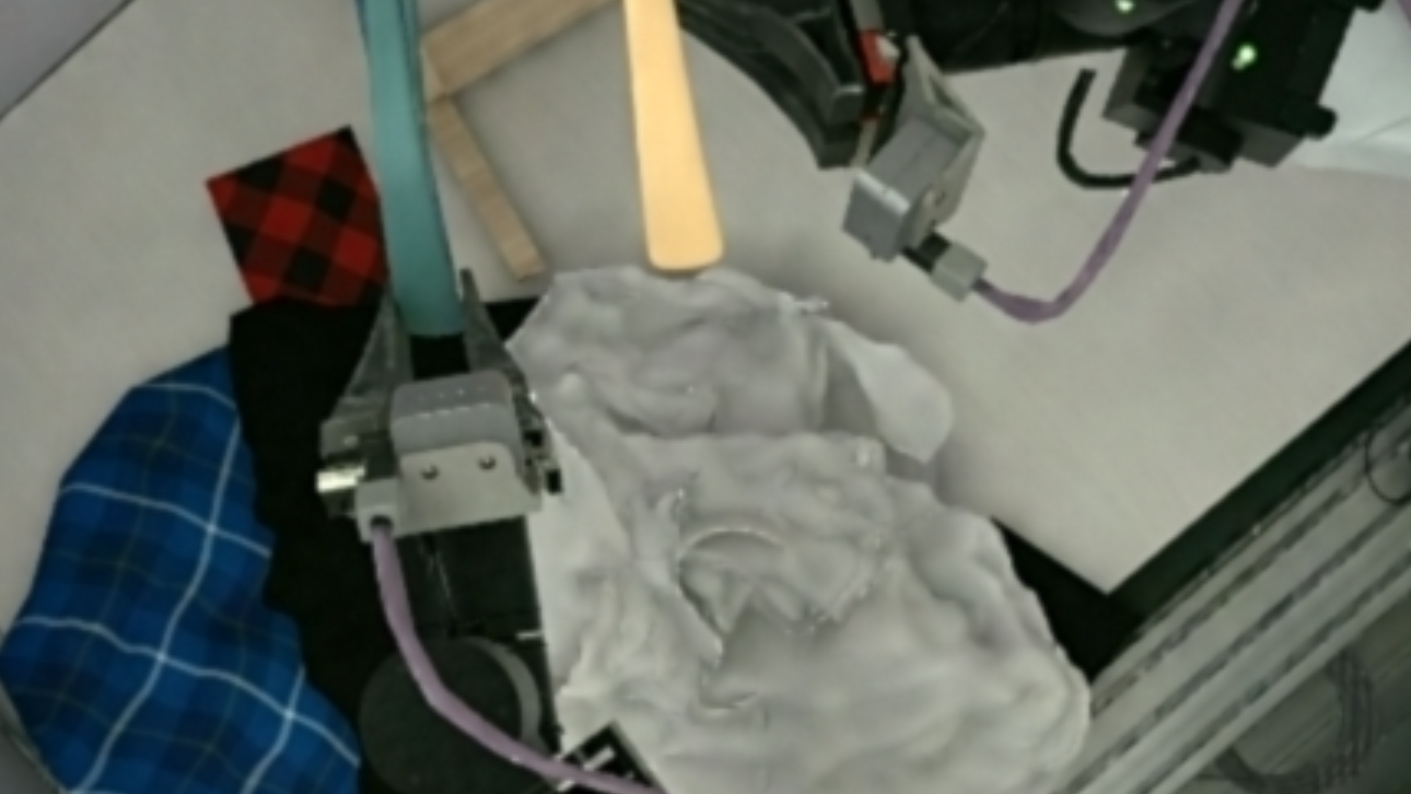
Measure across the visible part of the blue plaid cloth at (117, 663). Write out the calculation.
Real span ≈ 18.4 cm
Edges: (10, 699), (274, 611)
Span in pixels = √((274 - 10)² + (699 - 611)²) = 278 px
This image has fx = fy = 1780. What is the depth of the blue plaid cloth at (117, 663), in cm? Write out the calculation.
Distance = focal length · real span / span in pixels = 1780 · 18.4 / 278 = 117.8 cm
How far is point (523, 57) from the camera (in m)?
1.145
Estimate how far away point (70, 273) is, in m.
1.160
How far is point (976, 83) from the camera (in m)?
1.138
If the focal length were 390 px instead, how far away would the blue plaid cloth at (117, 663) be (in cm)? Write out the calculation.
Distance = focal length · real span / span in pixels = 390 · 18.4 / 278 = 25.8 cm
